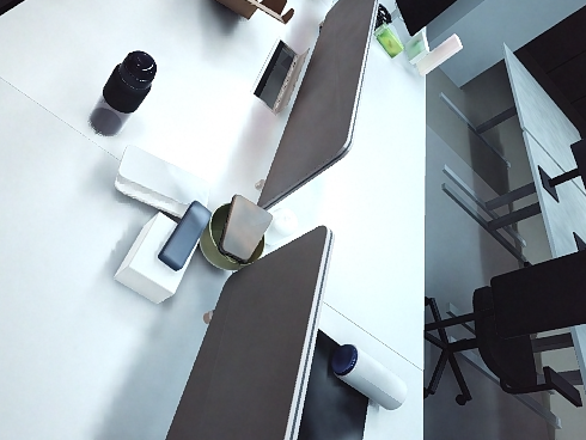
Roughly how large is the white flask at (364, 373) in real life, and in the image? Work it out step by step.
Actual size ≈ 20.1 cm
Edge pixels: (334, 353), (405, 400)
Size in pixels = √((405 - 334)² + (400 - 353)²) = 85 px
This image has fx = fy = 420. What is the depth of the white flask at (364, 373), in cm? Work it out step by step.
Distance = focal length × actual size / size in pixels = 420 × 20.1 / 85 = 99.3 cm
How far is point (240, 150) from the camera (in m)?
1.166
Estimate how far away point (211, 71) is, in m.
1.232
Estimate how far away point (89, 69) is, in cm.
96.8
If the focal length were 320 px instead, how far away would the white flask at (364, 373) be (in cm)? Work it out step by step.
Distance = focal length × actual size / size in pixels = 320 × 20.1 / 85 = 75.7 cm
